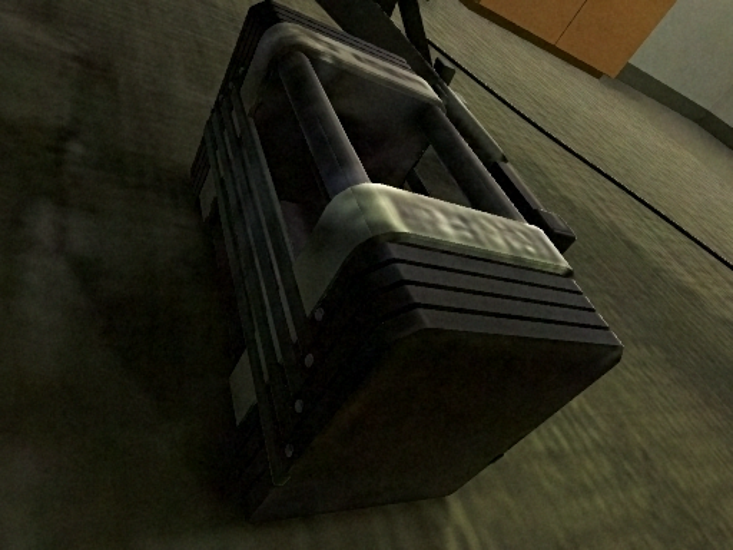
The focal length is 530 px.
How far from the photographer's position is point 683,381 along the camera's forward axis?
637mm

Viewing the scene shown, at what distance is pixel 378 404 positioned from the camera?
0.211 meters

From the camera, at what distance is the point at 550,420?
45.3 centimetres

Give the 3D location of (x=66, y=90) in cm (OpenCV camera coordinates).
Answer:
(-25.8, -15.8, 45.6)

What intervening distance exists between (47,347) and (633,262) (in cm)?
84.7

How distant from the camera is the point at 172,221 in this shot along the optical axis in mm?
403

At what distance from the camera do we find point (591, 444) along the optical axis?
457 mm

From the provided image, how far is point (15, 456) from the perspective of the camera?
0.240 metres

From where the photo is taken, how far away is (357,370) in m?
0.195

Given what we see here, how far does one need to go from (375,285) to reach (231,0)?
80.3 centimetres

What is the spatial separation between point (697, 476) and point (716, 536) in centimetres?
6.4

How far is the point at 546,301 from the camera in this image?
24.1 centimetres

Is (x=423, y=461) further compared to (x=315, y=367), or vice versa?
(x=423, y=461)

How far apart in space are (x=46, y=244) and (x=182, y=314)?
9.3 cm

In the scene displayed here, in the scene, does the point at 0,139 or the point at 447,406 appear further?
the point at 0,139

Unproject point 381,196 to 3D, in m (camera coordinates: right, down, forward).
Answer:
(0.006, -0.033, 0.225)

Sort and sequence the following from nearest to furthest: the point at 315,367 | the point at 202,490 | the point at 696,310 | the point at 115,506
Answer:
the point at 315,367 < the point at 115,506 < the point at 202,490 < the point at 696,310

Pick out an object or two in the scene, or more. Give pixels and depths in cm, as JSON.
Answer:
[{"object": "dumbbell", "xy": [385, 294], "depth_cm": 19.4}]
